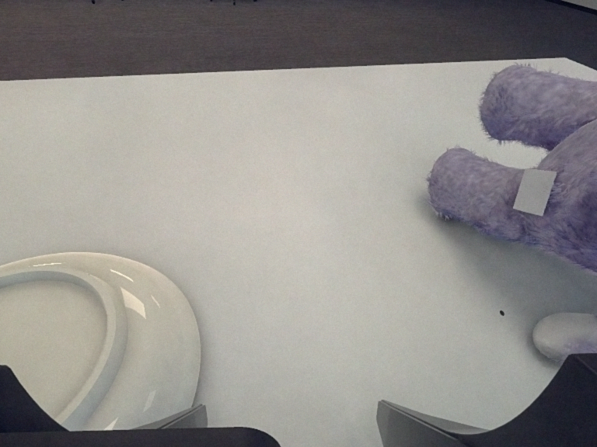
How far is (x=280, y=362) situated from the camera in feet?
0.66

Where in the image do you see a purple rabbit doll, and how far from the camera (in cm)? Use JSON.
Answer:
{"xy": [488, 201], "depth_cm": 23.5}

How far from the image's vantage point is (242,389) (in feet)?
0.62

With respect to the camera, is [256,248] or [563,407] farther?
[256,248]

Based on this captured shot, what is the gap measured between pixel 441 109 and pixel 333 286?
0.36 m

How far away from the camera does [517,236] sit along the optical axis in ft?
0.75

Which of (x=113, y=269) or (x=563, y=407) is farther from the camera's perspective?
(x=113, y=269)

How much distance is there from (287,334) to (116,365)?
0.311 feet

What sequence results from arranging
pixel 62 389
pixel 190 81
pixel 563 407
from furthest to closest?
pixel 190 81 > pixel 62 389 > pixel 563 407

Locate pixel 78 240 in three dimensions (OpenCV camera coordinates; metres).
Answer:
(-0.172, 0.014, 0.264)

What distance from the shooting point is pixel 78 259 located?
21.7cm

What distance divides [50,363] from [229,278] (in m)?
0.11

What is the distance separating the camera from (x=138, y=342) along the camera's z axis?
17.7 cm

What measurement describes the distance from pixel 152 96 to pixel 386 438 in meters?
0.48

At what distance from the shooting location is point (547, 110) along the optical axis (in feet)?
0.75

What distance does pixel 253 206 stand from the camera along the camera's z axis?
30.4cm

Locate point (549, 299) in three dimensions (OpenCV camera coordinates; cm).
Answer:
(18.0, 5.4, 24.3)

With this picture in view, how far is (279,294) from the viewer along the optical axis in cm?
23.6
